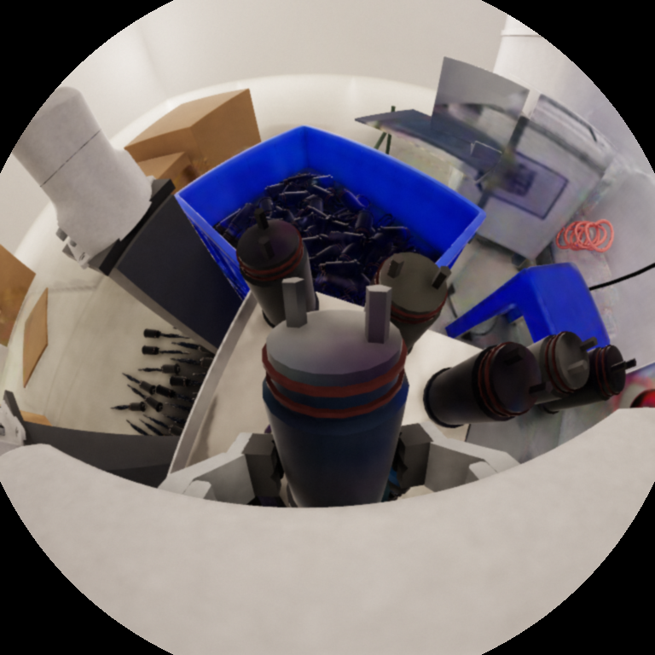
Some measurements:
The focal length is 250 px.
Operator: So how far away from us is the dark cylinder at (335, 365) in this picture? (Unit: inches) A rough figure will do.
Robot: 2 in
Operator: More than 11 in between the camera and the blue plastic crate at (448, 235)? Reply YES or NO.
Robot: YES
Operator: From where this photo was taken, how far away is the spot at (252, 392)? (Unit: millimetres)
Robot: 181 mm
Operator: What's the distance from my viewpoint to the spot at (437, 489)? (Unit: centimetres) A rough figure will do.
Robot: 6 cm
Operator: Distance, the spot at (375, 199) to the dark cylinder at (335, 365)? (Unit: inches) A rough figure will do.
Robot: 27 in
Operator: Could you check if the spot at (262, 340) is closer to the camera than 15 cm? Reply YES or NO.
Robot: NO
